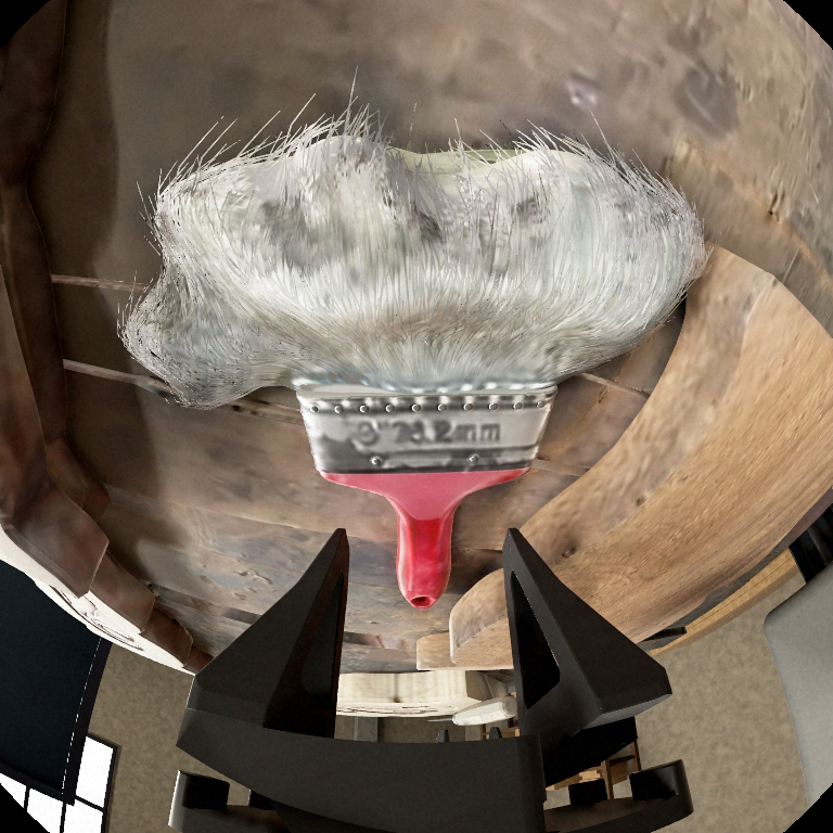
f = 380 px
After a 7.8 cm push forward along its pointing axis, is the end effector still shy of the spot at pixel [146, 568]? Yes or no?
no
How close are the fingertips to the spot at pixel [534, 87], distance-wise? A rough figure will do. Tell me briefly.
It measures 14 cm.
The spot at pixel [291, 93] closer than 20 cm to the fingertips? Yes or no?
yes
